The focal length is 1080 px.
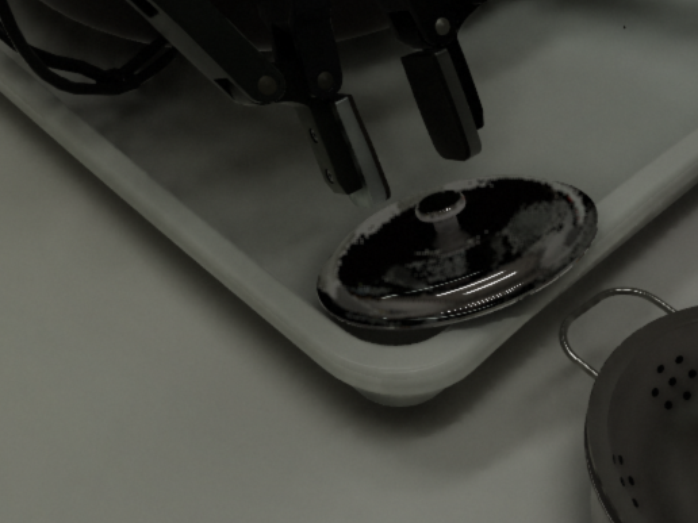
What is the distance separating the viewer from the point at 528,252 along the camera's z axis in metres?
0.329

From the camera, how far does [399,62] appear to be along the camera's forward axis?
0.474m

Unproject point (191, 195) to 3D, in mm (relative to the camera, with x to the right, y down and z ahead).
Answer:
(-61, -26, 417)

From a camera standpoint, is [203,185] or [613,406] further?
[203,185]

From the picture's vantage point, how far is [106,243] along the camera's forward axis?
0.404 metres

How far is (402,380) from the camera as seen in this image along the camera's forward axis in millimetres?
314

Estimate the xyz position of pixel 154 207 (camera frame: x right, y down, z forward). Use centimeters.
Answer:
(-6.7, -1.9, 37.1)

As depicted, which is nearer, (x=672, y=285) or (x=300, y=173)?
(x=672, y=285)

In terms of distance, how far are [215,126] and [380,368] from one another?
6.72 inches

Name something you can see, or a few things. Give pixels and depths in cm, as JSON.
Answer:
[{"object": "domed lid", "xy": [417, 252], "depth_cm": 35.0}]

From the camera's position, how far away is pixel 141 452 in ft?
1.114

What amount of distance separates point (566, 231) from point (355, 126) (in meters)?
0.073

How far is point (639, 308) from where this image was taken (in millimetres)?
374

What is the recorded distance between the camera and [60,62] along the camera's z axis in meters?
0.425

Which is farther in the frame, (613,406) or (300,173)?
(300,173)

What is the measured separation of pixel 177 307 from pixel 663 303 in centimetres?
16.4

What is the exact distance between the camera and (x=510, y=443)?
1.108ft

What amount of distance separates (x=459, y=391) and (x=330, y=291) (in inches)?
2.08
